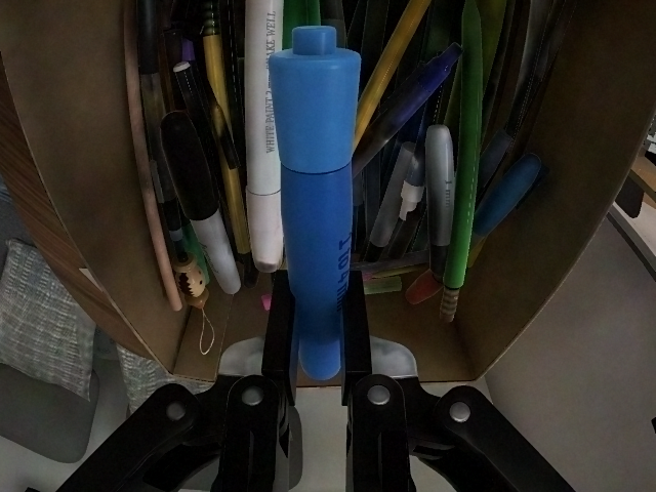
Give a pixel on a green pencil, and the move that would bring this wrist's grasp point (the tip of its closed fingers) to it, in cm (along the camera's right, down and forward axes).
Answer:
(454, 281), offset (6.4, 0.2, 4.3)

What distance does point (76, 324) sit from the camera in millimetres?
791

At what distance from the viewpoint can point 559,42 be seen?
0.09 m

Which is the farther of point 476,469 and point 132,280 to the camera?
point 132,280

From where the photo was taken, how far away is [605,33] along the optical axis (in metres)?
0.07

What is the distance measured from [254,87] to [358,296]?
0.277 ft

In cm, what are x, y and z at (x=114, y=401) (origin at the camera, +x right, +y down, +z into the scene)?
(-80.9, 58.8, 98.8)

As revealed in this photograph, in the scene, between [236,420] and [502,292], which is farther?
[502,292]

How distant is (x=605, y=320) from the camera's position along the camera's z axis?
99.3cm

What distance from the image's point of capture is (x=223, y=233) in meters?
0.17

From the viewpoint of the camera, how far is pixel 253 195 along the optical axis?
141 millimetres

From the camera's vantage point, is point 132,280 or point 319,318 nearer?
point 319,318

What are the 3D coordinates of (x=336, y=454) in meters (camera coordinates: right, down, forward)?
(0.033, 0.793, 1.099)

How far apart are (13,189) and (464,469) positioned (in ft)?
1.17

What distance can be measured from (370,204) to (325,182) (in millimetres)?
129

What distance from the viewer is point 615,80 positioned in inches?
3.01

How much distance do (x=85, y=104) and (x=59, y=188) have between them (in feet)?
0.11

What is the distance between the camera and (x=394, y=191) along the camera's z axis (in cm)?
15.4
